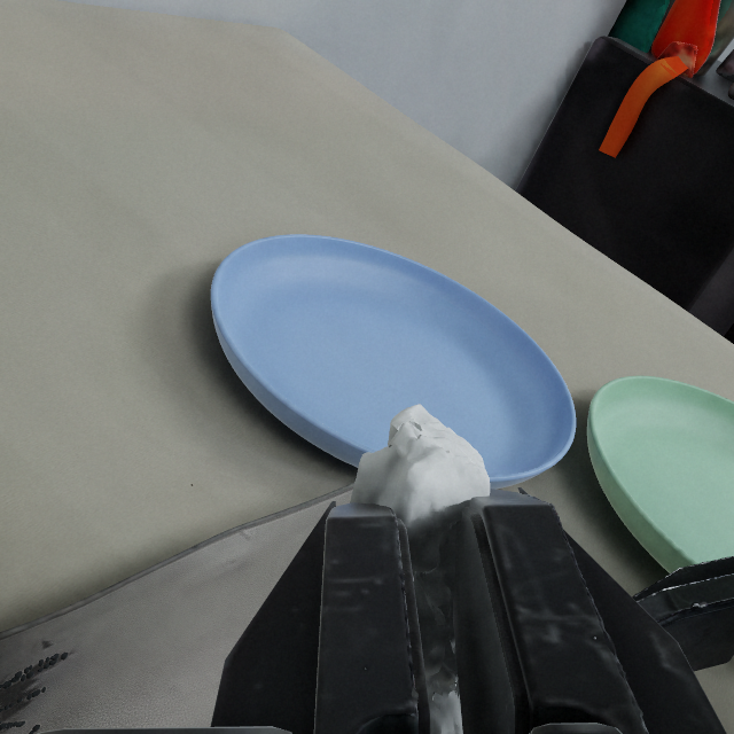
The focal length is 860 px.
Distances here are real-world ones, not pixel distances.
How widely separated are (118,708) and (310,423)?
0.449 feet

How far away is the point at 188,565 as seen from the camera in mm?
233

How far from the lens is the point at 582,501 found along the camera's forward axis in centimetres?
41.8

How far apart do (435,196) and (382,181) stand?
1.83 inches

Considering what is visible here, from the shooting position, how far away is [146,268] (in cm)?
43.4

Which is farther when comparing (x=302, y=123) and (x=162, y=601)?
(x=302, y=123)

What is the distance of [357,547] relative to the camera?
0.070m

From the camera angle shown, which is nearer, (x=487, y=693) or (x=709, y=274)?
(x=487, y=693)

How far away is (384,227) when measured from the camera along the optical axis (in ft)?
1.943

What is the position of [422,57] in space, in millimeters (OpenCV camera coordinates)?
(72, -399, 1108)

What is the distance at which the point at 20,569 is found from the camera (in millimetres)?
269

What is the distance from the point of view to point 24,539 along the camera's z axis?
0.278 m

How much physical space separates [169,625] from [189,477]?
0.318 ft

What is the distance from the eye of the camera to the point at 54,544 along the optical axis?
281 millimetres

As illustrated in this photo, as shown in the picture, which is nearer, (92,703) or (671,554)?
(92,703)

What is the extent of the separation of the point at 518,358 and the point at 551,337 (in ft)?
0.277

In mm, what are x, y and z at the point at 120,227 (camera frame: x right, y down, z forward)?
(-131, -74, 457)

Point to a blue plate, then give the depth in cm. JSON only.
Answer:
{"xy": [392, 341], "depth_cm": 46.3}
